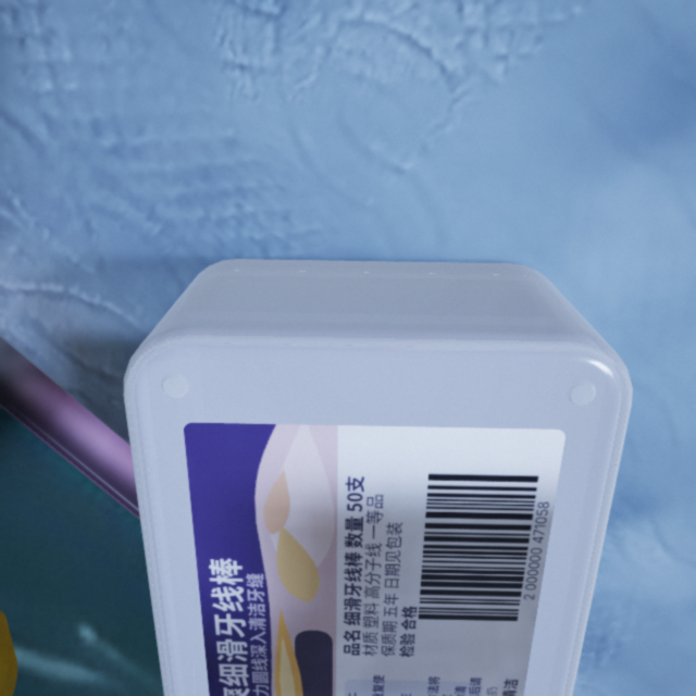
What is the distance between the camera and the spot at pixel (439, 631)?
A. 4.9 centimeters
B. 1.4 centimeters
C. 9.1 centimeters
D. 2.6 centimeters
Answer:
C.
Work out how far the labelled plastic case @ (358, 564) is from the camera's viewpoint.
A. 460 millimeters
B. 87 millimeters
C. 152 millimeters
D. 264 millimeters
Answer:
B.
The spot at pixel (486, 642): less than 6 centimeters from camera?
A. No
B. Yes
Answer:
A.
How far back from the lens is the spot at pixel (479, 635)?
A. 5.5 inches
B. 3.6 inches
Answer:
B.
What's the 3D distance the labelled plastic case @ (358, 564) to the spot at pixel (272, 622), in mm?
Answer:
15 millimeters
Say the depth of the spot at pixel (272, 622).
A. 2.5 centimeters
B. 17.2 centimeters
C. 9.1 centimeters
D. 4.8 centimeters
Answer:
C.
